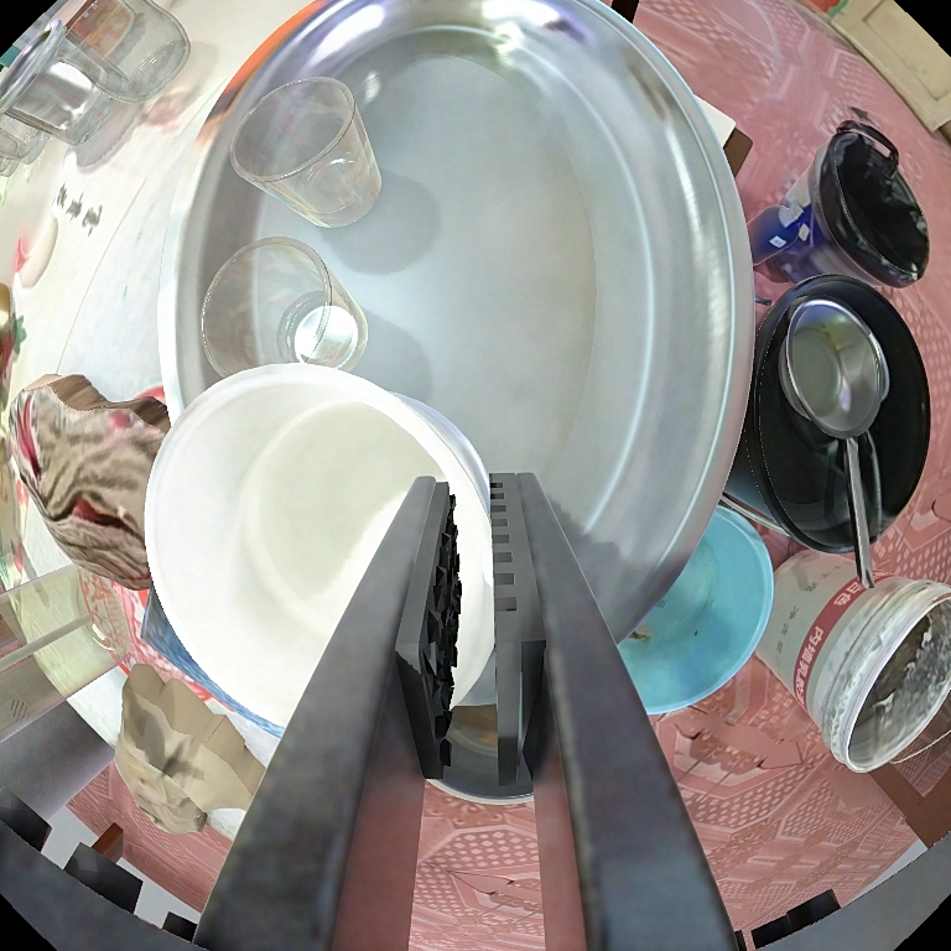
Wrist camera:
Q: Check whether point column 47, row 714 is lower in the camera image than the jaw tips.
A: Yes.
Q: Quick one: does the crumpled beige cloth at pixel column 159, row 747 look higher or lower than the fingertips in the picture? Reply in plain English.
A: In the picture, the crumpled beige cloth at pixel column 159, row 747 appears lower than the fingertips.
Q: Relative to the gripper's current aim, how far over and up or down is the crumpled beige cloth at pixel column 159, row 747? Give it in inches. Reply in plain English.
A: Needs 8.0 inches left and 7.6 inches down to point at the crumpled beige cloth.
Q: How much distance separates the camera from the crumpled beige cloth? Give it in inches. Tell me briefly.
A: Maybe 7.4 inches.
